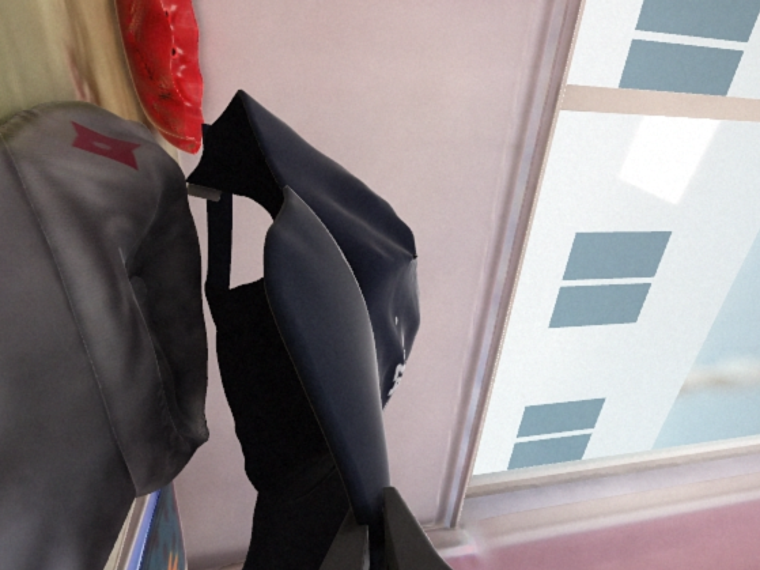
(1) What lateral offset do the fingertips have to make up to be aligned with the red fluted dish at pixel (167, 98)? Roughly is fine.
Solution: 15 centimetres left.
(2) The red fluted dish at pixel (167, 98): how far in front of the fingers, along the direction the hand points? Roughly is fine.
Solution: Approximately 29 centimetres.
